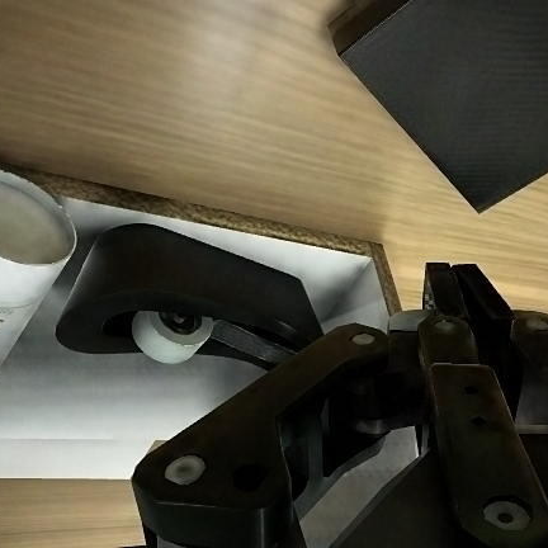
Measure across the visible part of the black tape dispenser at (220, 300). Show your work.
Actual span ≈ 14.4 cm
Endpoints: (75, 283), (315, 312)
Span in pixels = √((315 − 75)² + (312 − 283)²) = 242 px
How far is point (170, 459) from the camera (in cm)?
8.7
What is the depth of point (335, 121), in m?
0.318
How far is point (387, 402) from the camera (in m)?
0.124
